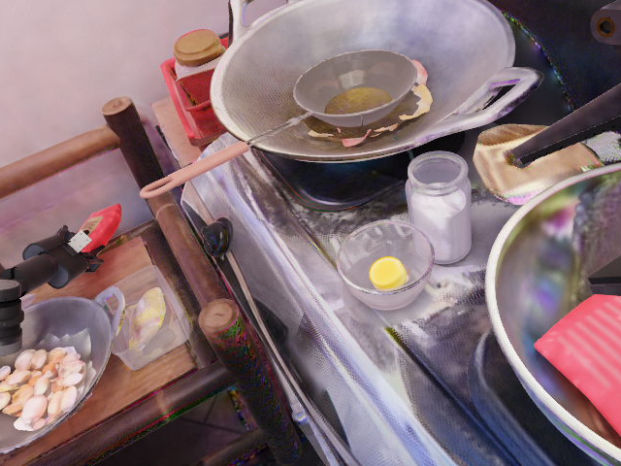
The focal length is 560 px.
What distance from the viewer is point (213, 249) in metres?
0.67

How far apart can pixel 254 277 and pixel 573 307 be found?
1.055 feet

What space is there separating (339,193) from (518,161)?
0.733 feet

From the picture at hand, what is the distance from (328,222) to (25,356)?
716 mm

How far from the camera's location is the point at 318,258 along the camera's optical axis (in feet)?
1.87

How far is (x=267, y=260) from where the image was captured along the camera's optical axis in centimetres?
60.8

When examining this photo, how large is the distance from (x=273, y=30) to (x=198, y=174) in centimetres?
30.6

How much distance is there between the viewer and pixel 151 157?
1151mm

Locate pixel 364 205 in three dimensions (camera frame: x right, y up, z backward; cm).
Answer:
(5.8, 3.0, -60.7)

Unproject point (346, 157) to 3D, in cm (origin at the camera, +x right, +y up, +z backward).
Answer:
(3.4, 7.0, -52.0)

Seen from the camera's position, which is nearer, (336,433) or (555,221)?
(555,221)

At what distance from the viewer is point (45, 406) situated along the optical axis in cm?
91.7

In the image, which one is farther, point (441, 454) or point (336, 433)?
point (336, 433)

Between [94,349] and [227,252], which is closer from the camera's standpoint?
[227,252]

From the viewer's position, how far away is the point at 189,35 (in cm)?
99.1

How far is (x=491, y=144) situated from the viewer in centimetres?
44.9

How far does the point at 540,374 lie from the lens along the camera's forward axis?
0.39m
